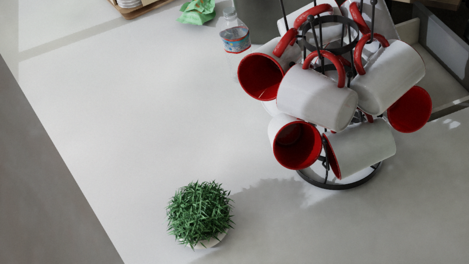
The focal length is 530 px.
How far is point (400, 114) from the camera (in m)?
1.029
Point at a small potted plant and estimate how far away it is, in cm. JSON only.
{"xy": [189, 219], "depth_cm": 91.1}
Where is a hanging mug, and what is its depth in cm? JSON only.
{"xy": [299, 134], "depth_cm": 102.7}
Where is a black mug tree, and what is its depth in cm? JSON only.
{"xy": [306, 45], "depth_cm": 88.5}
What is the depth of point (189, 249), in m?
0.974
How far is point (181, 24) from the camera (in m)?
1.515
